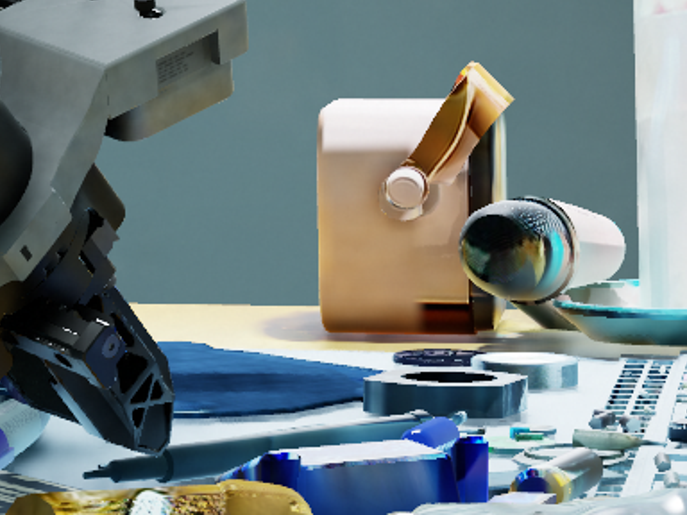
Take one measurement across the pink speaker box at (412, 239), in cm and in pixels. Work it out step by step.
Physical size ~ 8.6 cm
Edges: (411, 334), (415, 100)
Size in the image = sqrt((415 - 411)**2 + (334 - 100)**2) = 234 px
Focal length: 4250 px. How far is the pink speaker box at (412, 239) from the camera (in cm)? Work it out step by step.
Distance = focal length * physical size / size in the image = 4250 * 8.6 / 234 = 156.2 cm
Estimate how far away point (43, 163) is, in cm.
108.2
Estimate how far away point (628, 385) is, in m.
1.403
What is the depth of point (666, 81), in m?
1.514
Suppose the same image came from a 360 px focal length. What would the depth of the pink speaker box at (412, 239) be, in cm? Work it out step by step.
Distance = focal length * physical size / size in the image = 360 * 8.6 / 234 = 13.2 cm
